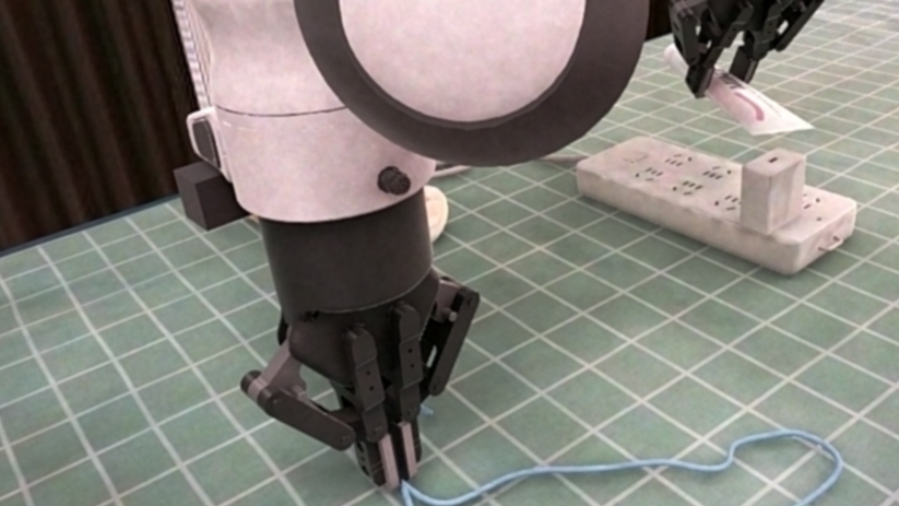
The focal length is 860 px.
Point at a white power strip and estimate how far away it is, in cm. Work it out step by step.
Position in the image: (624, 178)
Opposite edges: (577, 163), (840, 243)
Size in pixels = √((840 - 577)² + (243 - 163)²) = 275 px
Actual size ≈ 23.0 cm
Depth = focal length × actual size / size in pixels = 860 × 23.0 / 275 = 71.9 cm
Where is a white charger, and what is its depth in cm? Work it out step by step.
Position in the image: (769, 206)
Opposite edges: (768, 236), (775, 148)
Size in pixels = √((775 - 768)² + (236 - 148)²) = 88 px
Actual size ≈ 6.5 cm
Depth = focal length × actual size / size in pixels = 860 × 6.5 / 88 = 63.5 cm
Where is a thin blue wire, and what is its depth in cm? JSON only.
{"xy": [601, 468], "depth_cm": 45.2}
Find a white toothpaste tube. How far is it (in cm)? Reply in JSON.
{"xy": [766, 119], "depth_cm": 69.5}
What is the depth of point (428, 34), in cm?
21.7
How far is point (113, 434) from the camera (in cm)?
52.3
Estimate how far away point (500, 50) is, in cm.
21.8
